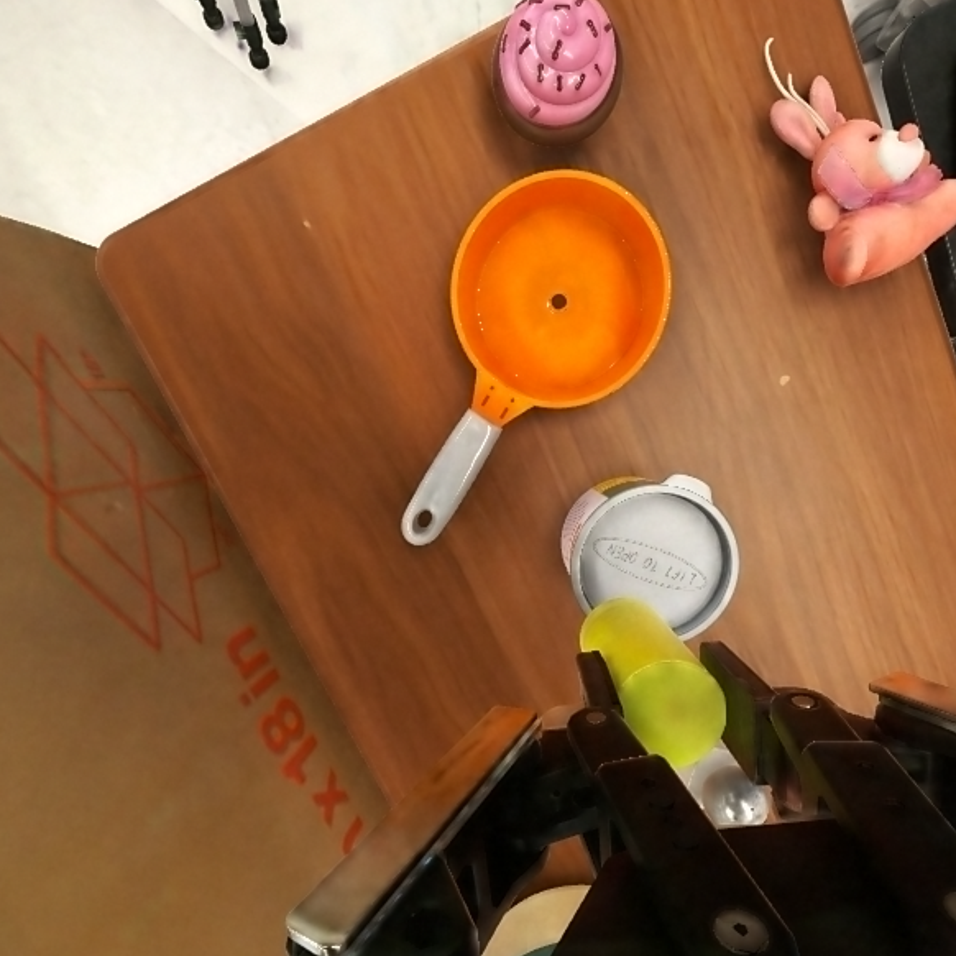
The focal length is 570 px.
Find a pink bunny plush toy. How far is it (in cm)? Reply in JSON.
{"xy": [863, 168], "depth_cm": 22.4}
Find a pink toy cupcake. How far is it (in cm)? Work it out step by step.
Position in the image: (562, 82)
Endpoints: (491, 64), (624, 64)
Size in the image = 624 − 491 = 133 px
Actual size ≈ 5.1 cm
Depth = focal length × actual size ÷ size in the image = 570 × 5.1 ÷ 133 = 21.9 cm
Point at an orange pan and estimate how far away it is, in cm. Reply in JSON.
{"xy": [547, 240], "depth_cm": 24.9}
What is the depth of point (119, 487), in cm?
26.1
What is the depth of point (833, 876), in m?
0.077
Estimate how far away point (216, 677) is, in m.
0.270
